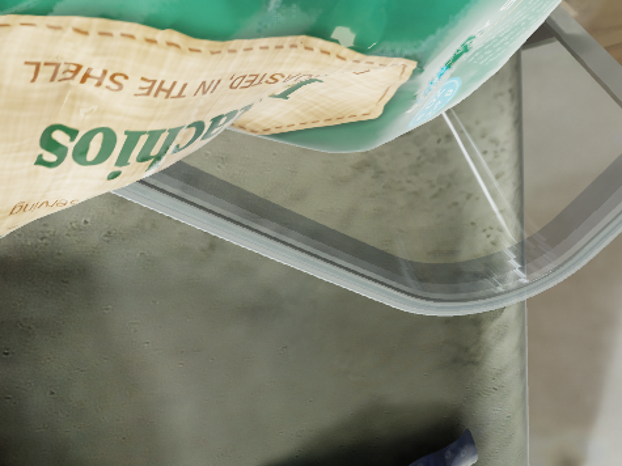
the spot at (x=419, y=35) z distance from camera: 19.6cm
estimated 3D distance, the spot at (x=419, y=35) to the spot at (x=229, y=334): 18.9cm
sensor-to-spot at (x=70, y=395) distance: 35.7cm
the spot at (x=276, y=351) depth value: 36.8cm
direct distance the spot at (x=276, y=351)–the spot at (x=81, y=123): 22.0cm
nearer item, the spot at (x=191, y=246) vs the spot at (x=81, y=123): The spot at (x=81, y=123)
